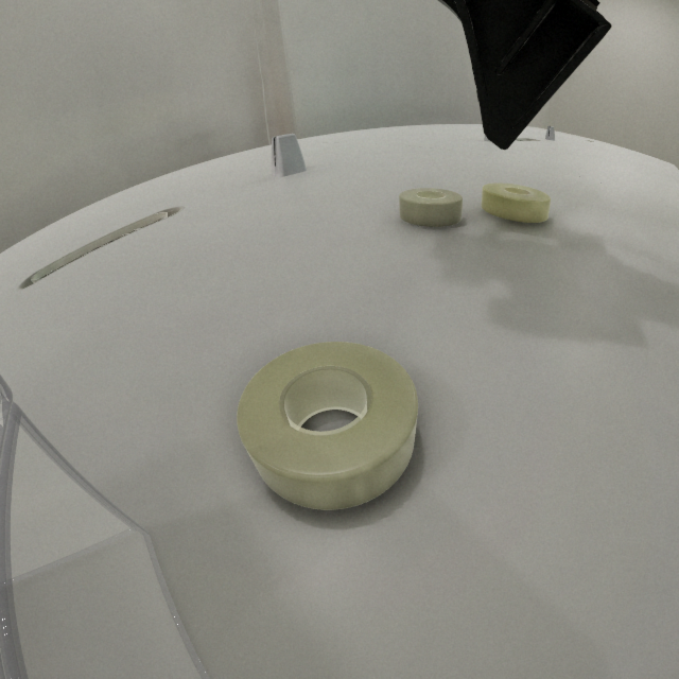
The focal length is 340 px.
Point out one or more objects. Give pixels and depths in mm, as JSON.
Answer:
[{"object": "small tapered block", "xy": [291, 160], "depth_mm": 431}, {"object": "cable slot cover", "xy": [93, 246], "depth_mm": 339}]

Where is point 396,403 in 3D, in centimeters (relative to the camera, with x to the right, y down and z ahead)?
(1.4, 1.6, 8.2)

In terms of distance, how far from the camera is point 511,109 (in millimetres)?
111

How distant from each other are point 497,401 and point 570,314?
71mm

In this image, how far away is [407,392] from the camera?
0.085m

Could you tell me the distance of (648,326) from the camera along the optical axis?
0.390ft

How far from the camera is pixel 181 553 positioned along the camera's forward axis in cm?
7.0

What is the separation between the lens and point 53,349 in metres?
0.153

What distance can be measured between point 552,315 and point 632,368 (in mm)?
45

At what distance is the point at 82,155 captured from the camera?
997 millimetres

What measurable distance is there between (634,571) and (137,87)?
5.800 feet

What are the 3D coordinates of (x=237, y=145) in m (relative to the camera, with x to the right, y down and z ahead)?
(-0.510, -0.964, 1.456)

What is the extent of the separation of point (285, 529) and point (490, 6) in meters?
0.202

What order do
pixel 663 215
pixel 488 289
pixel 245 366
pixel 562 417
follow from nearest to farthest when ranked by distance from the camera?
pixel 562 417, pixel 245 366, pixel 488 289, pixel 663 215

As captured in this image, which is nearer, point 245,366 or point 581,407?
point 581,407

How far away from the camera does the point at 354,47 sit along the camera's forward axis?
1370 millimetres

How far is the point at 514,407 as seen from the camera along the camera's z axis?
0.321 feet

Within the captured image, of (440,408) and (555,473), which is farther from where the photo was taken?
(440,408)
